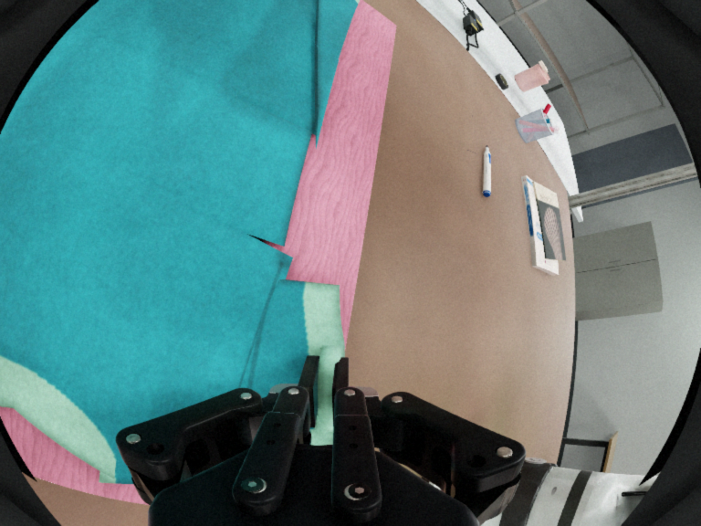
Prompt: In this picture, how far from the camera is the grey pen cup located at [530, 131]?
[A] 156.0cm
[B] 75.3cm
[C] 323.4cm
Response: [B]

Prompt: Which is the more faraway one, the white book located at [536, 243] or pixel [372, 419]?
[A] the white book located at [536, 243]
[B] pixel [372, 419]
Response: [A]

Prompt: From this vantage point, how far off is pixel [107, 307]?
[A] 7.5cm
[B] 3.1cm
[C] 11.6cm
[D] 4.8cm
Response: [C]

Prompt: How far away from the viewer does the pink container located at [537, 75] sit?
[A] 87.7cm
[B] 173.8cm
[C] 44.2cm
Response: [A]

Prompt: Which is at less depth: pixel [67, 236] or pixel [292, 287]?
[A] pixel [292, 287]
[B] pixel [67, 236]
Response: [B]

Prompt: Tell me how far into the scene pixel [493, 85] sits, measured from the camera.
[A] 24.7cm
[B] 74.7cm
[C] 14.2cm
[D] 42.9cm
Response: [B]

